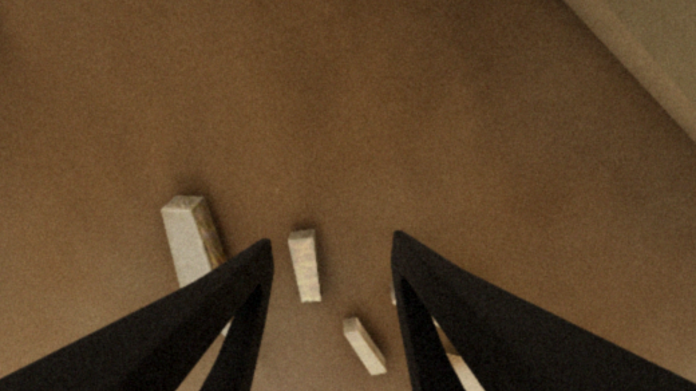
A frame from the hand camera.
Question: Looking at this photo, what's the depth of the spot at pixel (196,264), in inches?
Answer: Approximately 5.1 inches.

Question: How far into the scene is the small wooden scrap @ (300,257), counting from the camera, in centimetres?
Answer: Somewhere near 13.7 centimetres.

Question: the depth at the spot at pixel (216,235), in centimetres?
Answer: The camera is 13.6 centimetres from the spot at pixel (216,235).

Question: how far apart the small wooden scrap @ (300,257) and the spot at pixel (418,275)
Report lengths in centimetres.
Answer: About 8.4 centimetres apart.

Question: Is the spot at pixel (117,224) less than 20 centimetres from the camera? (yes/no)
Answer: yes

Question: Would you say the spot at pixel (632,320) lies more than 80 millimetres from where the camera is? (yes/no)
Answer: yes

